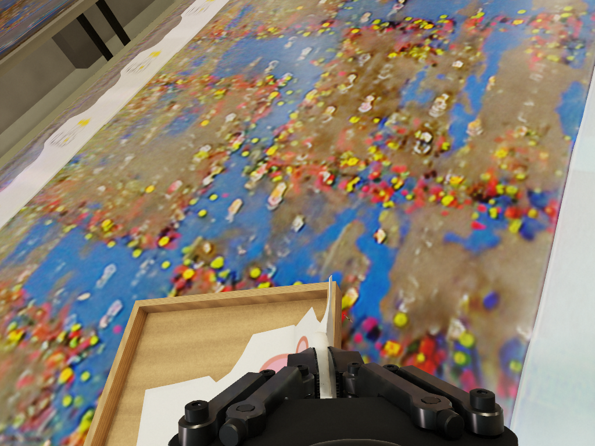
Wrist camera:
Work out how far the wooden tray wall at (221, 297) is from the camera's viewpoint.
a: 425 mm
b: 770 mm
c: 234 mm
a: 425 mm
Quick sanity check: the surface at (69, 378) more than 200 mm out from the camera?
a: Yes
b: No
a: Yes
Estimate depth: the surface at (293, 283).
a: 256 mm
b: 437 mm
b: 437 mm
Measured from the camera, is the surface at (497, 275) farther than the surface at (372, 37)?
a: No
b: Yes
a: No
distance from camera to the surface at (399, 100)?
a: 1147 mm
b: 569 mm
b: 569 mm
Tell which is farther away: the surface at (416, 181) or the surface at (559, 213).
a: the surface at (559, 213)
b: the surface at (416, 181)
b: the surface at (416, 181)
